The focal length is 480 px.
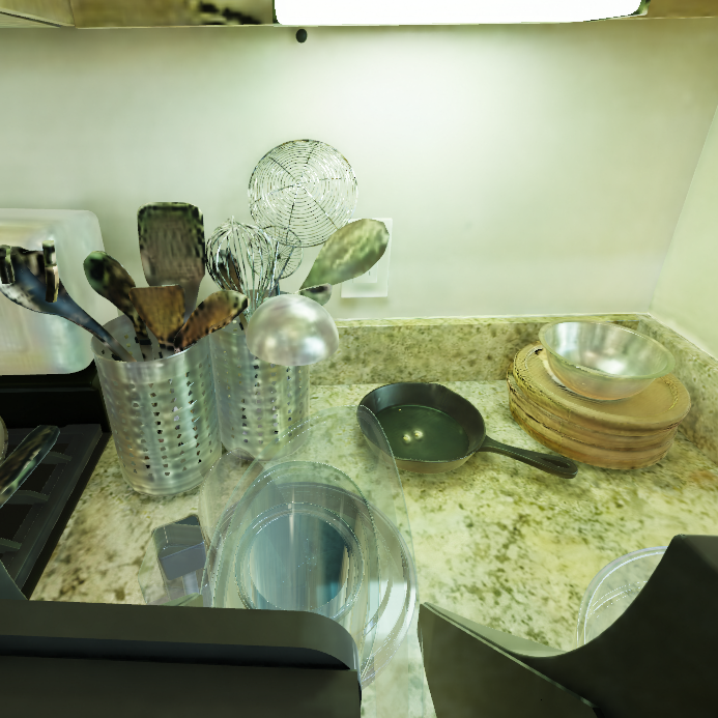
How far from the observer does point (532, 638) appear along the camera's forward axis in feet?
1.475

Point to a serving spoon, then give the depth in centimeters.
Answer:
[354,248], 50.5 centimeters

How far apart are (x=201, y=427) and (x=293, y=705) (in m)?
0.514

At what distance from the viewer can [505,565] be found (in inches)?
19.91

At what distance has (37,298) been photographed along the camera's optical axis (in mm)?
410

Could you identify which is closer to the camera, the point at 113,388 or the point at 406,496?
the point at 113,388

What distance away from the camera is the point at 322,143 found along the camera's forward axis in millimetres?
555

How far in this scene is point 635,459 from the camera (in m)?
0.608

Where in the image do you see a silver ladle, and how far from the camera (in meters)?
[279, 329], 0.404 meters

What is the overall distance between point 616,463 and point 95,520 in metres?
0.591

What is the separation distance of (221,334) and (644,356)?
505 millimetres

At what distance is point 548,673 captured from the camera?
8.2 centimetres

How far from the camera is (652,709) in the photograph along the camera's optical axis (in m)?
0.061

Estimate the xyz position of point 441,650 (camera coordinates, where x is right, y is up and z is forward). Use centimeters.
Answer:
(1.9, -7.0, 13.0)

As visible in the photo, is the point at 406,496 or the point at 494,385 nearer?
the point at 406,496

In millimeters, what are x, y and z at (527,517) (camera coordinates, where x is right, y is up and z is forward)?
(172, -162, 557)

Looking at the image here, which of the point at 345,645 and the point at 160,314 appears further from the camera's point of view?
the point at 160,314

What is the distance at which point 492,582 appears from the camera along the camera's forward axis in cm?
48.9

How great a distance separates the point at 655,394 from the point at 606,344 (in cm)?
7.7

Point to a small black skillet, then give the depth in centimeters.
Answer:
(443, 442), 63.9 centimeters

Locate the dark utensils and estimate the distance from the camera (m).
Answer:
(24, 267), 0.394 m

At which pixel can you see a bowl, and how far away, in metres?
(619,360), 0.657 metres

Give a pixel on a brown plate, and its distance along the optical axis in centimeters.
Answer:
(568, 442), 61.4 centimeters
